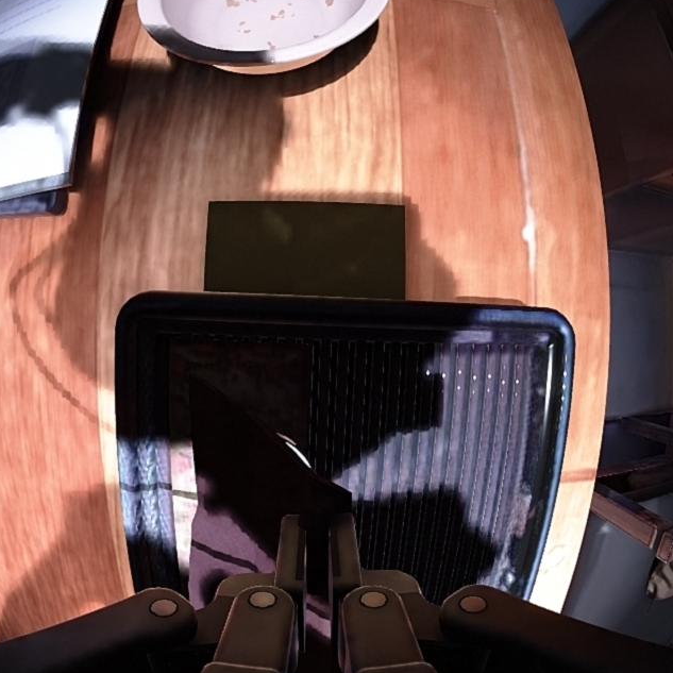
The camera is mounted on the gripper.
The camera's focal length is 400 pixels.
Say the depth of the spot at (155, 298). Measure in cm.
about 19.6 cm

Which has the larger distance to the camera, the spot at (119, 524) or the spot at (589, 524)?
the spot at (589, 524)

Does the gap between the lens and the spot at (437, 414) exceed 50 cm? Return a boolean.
false

